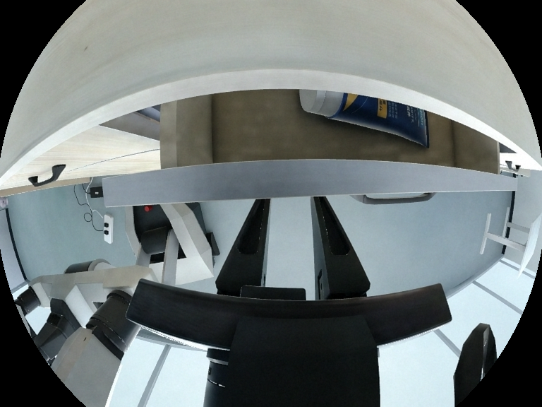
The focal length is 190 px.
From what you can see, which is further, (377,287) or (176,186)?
(377,287)

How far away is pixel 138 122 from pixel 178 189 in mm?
96

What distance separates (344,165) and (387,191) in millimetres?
30

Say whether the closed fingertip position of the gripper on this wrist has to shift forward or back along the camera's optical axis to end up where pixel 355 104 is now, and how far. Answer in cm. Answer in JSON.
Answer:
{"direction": "forward", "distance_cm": 2.6}

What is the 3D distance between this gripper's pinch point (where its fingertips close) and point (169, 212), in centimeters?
89.9

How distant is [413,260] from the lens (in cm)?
122.1

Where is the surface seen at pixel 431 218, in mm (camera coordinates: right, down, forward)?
(1330, 126, 1169)

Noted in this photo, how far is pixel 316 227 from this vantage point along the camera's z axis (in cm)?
9.5

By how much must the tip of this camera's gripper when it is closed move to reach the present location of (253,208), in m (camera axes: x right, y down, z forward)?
(-0.023, 0.006, -0.018)

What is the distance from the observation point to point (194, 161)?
0.135m

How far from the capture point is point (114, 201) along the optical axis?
83 millimetres

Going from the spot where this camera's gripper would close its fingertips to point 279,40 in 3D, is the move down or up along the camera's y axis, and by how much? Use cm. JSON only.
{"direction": "up", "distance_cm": 5.8}

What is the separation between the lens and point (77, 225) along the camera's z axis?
102.7 centimetres

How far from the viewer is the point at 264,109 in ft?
0.606

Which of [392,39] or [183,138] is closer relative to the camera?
[392,39]

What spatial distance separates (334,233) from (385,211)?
1.285m

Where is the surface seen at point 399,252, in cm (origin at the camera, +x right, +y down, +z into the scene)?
(98.7, 37.8, 119.4)

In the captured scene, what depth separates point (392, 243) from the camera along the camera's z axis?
1175mm

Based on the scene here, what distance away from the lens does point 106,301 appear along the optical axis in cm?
20.2

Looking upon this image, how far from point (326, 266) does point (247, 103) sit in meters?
0.180

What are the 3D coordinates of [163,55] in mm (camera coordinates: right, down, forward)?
(-44, -60, 51)

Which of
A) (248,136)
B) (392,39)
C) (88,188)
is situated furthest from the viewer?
(88,188)

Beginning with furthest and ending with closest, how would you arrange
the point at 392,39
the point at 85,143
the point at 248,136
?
the point at 248,136 > the point at 85,143 > the point at 392,39

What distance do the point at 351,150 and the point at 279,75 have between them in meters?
0.162

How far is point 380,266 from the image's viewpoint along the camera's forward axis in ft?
3.940

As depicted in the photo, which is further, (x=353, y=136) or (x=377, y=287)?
(x=377, y=287)

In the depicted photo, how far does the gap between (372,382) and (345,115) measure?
7.33 inches
